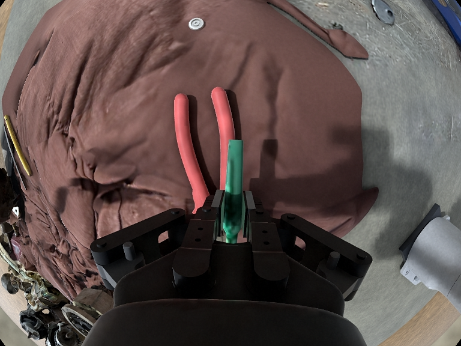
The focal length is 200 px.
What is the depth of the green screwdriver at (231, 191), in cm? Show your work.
Actual size ~ 1.3 cm
Endpoints: (225, 191), (242, 191)
Apparent size = 242 - 225 = 17 px
Depth = focal length * actual size / apparent size = 200 * 1.3 / 17 = 15.3 cm
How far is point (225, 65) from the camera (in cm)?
17.7
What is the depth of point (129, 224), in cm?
21.0
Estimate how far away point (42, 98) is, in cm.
18.4
